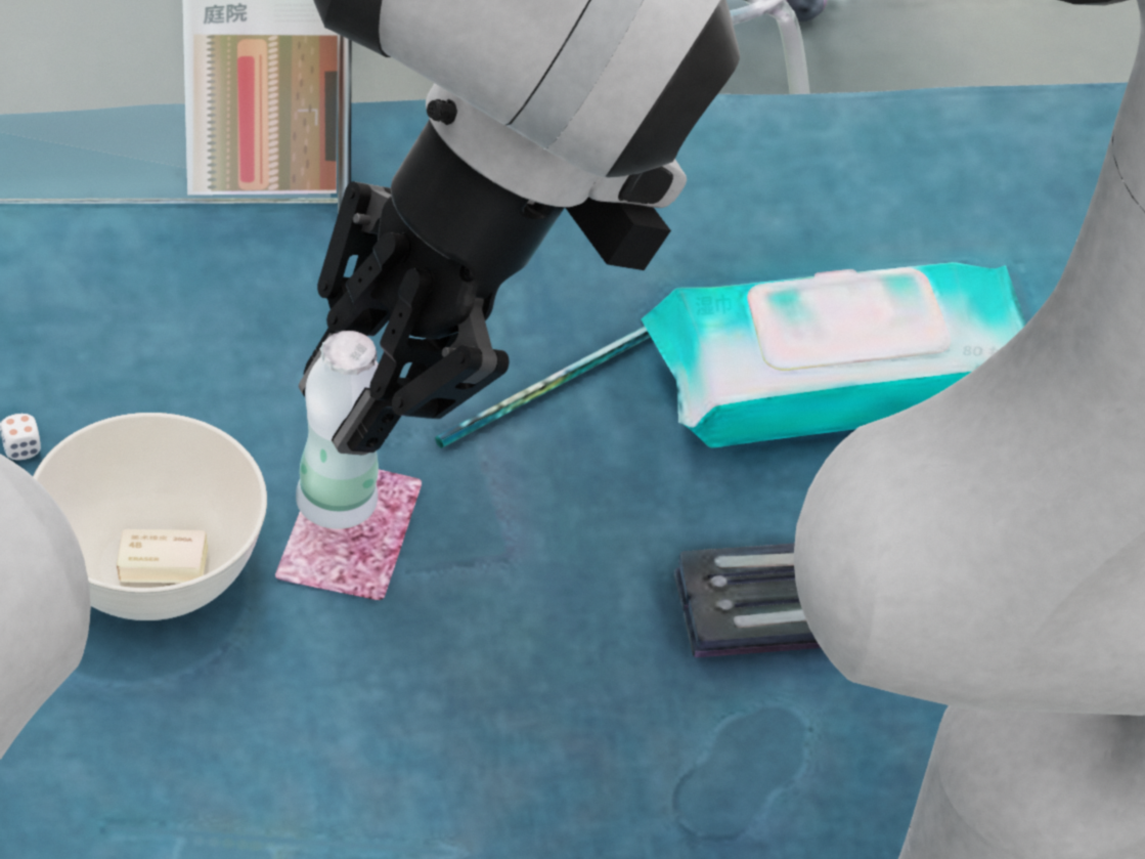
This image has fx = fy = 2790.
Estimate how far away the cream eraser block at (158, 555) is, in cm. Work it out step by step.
True size ≈ 4.4 cm
Edges: (117, 555), (206, 557)
Size in the image = √((206 − 117)² + (557 − 555)²) = 89 px
Depth = focal length × true size ÷ size in the image = 2790 × 4.4 ÷ 89 = 137.9 cm
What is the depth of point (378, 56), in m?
2.784
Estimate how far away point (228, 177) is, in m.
1.579
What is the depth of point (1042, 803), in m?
1.076
